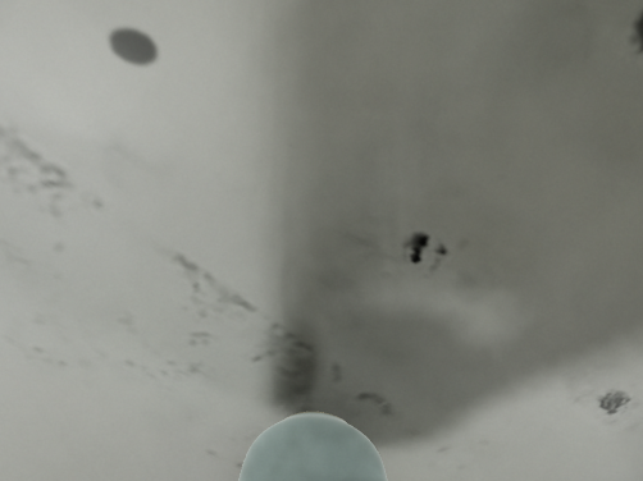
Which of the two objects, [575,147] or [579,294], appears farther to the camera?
[579,294]

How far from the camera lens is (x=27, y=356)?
164mm

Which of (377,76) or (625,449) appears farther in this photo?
(625,449)

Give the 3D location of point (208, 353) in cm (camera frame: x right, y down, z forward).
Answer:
(-3.3, 3.3, 16.5)

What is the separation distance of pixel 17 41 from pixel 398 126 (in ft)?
0.276

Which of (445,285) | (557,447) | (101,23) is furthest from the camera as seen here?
(557,447)

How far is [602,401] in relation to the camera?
17.9 centimetres

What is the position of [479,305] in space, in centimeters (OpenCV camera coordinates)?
(4.4, 1.8, 15.7)

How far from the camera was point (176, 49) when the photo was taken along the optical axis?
0.116 m

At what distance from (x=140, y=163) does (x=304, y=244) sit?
0.045m

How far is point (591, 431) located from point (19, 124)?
0.626ft

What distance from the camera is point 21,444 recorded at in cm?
18.5

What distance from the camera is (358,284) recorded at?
152 mm

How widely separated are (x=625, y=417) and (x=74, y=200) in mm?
178

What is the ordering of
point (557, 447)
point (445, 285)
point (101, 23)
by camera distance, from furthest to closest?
point (557, 447)
point (445, 285)
point (101, 23)

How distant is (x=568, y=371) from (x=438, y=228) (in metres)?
0.068

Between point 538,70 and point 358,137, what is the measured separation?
4.2 cm

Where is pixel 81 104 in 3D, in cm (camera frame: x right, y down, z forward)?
(-5.4, -3.0, 12.2)

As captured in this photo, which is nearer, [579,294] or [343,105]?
[343,105]

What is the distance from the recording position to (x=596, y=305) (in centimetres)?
15.8

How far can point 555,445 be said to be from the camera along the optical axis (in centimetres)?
19.1

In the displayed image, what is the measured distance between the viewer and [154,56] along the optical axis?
0.117 m

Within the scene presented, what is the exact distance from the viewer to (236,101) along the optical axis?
0.123 metres
